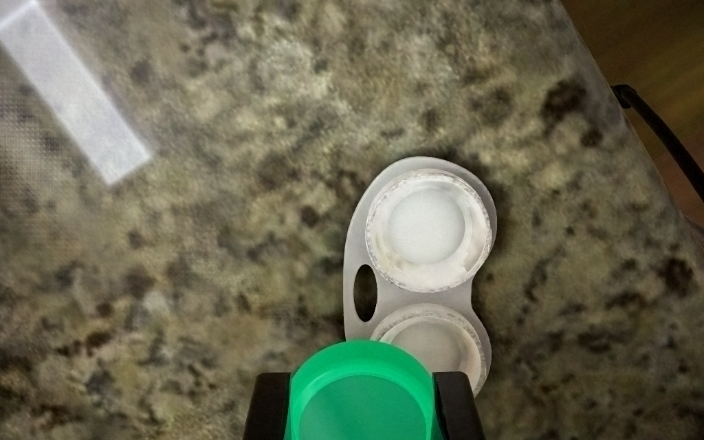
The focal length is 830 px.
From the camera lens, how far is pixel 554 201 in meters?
0.196

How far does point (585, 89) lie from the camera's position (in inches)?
7.48

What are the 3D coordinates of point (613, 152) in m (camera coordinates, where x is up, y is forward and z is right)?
(0.016, 0.193, 0.061)

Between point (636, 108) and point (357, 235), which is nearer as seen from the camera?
point (357, 235)

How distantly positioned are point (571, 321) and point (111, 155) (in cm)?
11.7

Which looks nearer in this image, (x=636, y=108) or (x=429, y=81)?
(x=429, y=81)

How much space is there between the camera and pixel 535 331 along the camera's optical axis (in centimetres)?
20.5

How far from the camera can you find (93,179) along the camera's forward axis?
19.4 cm

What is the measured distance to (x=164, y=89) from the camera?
0.620 feet

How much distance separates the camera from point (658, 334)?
0.673ft

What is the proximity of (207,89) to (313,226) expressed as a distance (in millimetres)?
40

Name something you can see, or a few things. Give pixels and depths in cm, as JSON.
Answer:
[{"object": "power cord", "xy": [660, 128], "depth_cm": 40.8}]

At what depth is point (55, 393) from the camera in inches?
8.24

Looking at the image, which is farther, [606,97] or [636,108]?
[636,108]

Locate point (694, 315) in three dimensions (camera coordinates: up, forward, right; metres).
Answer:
(-0.023, 0.204, 0.084)

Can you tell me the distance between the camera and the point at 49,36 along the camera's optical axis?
18.6cm

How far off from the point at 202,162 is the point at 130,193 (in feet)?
0.061

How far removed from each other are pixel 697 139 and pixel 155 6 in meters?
1.001
